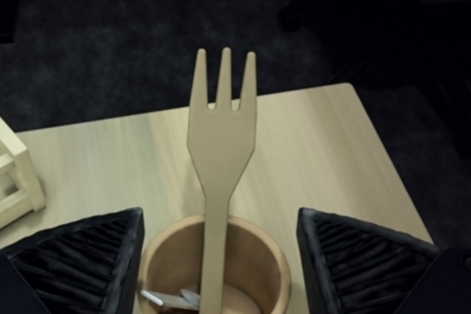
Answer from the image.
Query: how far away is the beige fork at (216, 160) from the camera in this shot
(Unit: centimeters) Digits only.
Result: 23.5
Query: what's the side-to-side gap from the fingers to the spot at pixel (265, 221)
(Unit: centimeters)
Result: 2.3 to the right
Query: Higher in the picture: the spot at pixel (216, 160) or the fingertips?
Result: the spot at pixel (216, 160)
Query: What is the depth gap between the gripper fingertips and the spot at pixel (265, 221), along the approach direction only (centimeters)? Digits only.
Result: 8.4
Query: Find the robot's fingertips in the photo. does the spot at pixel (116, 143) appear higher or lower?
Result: higher
